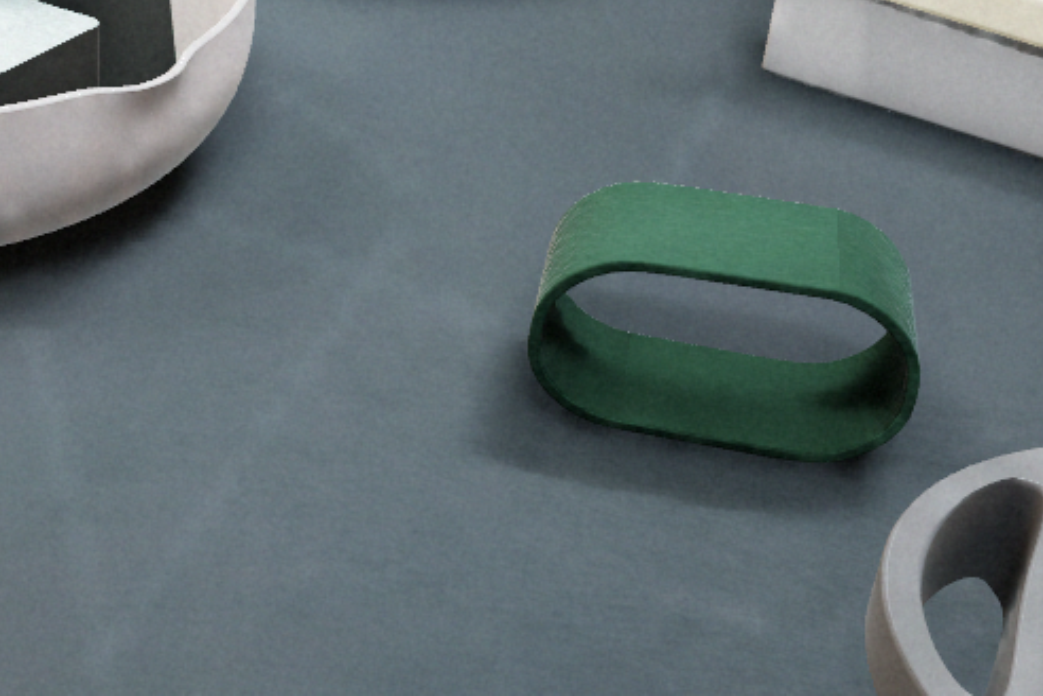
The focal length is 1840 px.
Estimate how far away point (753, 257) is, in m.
0.238
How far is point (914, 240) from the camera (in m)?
0.305
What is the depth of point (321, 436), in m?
0.238
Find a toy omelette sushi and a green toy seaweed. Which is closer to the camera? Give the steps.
Toy omelette sushi: at (961, 64), depth ≈ 33.5 cm
Green toy seaweed: at (717, 221), depth ≈ 24.5 cm
Compare the depths: 24.5 < 33.5
Answer: green toy seaweed
